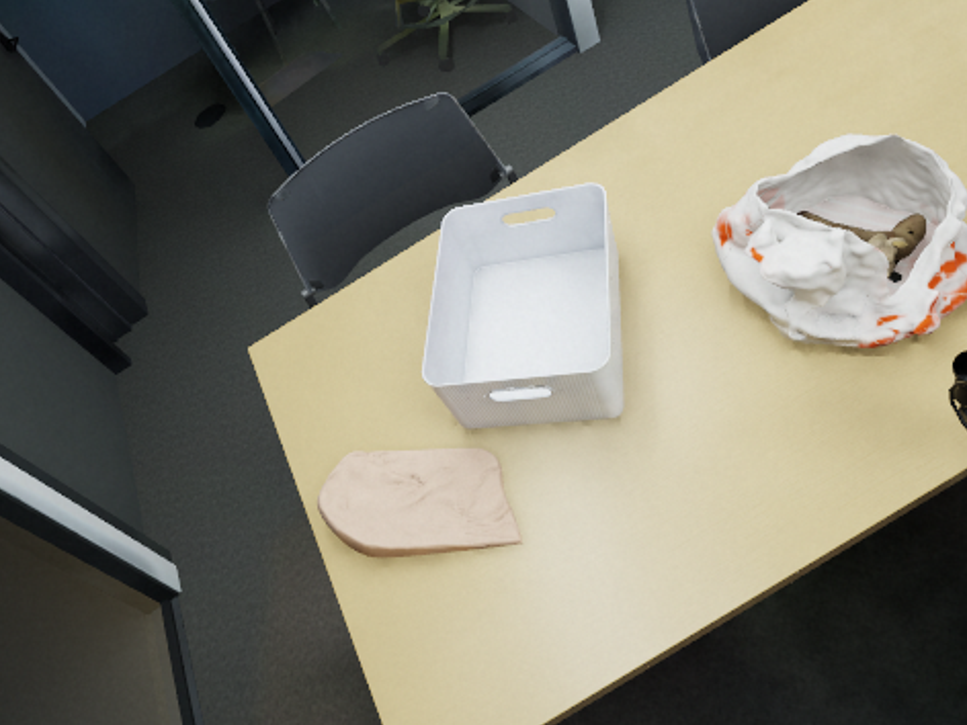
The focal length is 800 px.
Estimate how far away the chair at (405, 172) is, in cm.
169.6
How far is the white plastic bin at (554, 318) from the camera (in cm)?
142.8
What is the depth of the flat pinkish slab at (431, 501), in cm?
130.1
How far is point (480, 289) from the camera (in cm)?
152.1
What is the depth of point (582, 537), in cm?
116.3
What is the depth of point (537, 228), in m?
1.450
